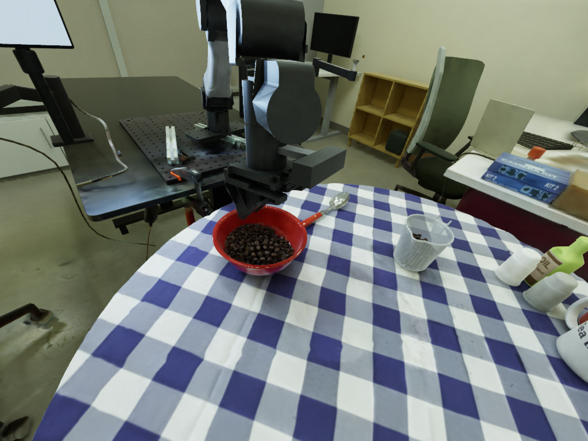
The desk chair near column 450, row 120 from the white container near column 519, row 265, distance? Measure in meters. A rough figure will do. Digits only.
1.60
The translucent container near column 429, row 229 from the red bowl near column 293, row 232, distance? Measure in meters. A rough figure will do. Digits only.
0.27
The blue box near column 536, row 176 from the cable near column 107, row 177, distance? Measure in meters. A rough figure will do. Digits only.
1.19
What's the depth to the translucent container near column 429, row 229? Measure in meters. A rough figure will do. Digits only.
0.47
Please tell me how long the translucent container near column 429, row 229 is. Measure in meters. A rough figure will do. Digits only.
0.11
